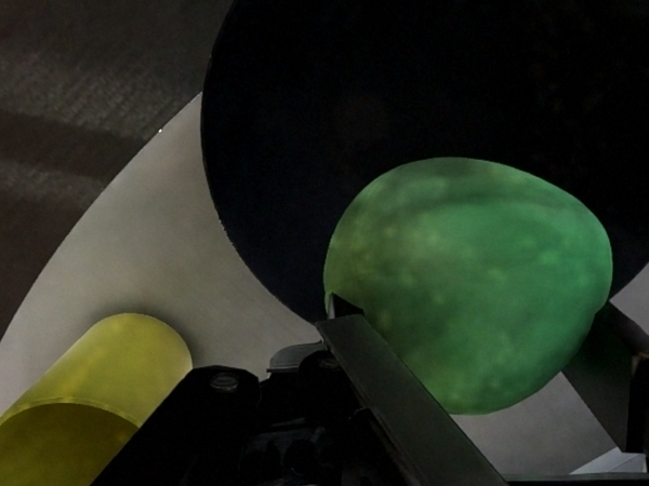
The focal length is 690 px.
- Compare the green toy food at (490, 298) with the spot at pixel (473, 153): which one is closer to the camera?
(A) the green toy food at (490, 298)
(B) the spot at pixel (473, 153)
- A
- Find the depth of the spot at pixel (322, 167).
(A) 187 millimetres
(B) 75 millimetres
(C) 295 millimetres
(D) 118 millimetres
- C
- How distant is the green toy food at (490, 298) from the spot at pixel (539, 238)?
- 16 millimetres
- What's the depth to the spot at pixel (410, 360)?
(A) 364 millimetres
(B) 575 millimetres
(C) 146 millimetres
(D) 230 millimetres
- C
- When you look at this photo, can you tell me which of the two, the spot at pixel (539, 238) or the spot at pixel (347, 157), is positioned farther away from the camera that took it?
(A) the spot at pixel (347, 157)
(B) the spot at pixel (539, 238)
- A
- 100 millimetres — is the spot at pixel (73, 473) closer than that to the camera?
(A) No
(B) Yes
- A
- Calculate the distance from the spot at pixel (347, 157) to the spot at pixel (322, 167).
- 12 millimetres
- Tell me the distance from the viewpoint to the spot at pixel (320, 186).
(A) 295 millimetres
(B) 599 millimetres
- A
